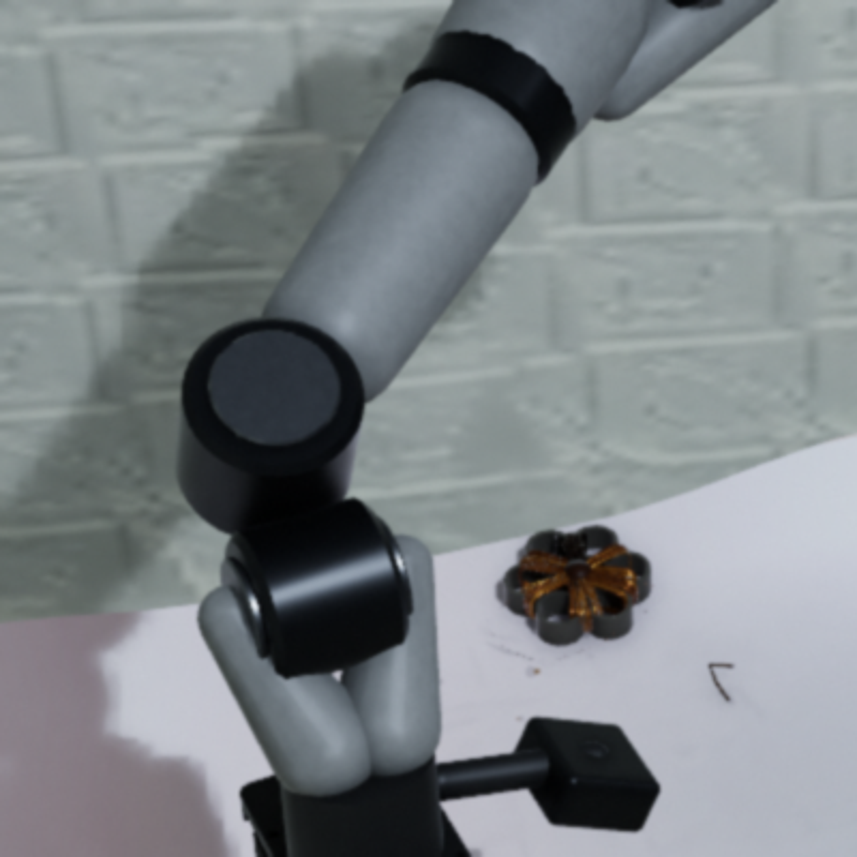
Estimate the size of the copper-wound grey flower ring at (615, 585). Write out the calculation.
Real span ≈ 6.5 cm
Edge pixels: (503, 593), (650, 578)
Apparent span = sqrt((650 - 503)^2 + (593 - 578)^2) = 148 px
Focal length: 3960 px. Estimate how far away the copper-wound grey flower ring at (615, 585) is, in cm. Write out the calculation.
Distance = focal length * real span / apparent span = 3960 * 6.5 / 148 = 173.9 cm
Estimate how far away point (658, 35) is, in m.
1.511
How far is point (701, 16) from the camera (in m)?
1.514
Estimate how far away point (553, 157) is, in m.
1.474
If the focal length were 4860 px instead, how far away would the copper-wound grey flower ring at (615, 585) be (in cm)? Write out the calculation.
Distance = focal length * real span / apparent span = 4860 * 6.5 / 148 = 213.4 cm
